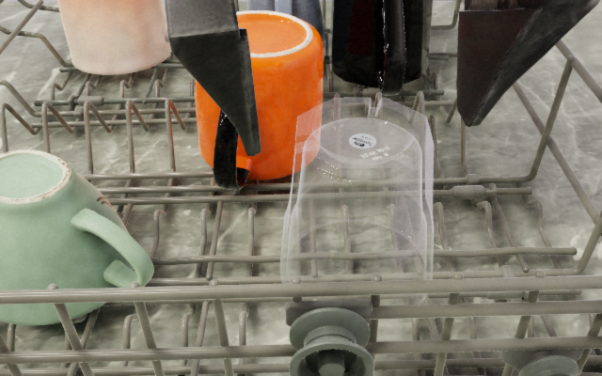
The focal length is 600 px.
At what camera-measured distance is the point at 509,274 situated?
32.9 cm

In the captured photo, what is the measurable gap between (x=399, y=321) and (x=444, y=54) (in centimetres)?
30.2

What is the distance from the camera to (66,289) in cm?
21.1

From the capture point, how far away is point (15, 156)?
310mm

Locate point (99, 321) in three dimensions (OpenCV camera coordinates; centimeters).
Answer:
(-11.0, 7.3, 32.5)

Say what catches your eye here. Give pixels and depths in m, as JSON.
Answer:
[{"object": "dark wire dish rack", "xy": [313, 350], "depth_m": 0.198}]

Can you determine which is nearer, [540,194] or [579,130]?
[540,194]

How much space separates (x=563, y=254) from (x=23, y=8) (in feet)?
2.023

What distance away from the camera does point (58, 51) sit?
23.05 inches

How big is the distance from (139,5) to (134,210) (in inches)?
7.60

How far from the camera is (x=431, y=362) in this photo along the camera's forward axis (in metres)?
0.287

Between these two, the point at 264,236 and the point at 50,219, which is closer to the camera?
the point at 50,219

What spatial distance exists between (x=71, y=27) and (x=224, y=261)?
0.920 ft

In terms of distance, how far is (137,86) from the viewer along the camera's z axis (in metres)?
0.526

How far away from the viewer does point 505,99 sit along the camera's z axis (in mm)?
492

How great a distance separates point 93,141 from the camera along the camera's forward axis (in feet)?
1.513

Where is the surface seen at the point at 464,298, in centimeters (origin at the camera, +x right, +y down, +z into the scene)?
(9.0, 6.1, 33.1)

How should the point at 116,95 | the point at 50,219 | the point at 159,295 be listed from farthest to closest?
1. the point at 116,95
2. the point at 50,219
3. the point at 159,295
